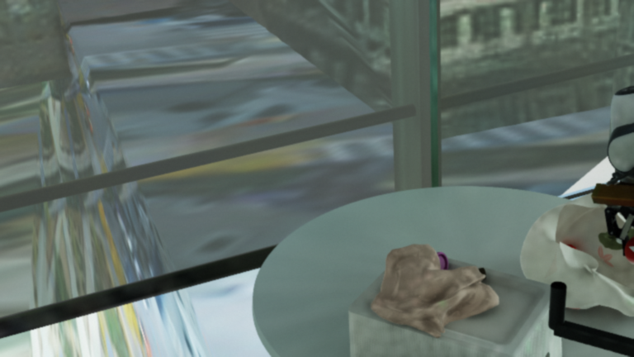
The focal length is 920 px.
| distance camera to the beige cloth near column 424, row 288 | 173 centimetres. |
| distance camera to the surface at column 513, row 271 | 218 centimetres. |
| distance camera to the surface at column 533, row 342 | 169 centimetres. |
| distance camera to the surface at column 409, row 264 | 178 centimetres. |
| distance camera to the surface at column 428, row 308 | 170 centimetres. |
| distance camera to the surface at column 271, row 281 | 221 centimetres. |
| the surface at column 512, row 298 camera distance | 179 centimetres. |
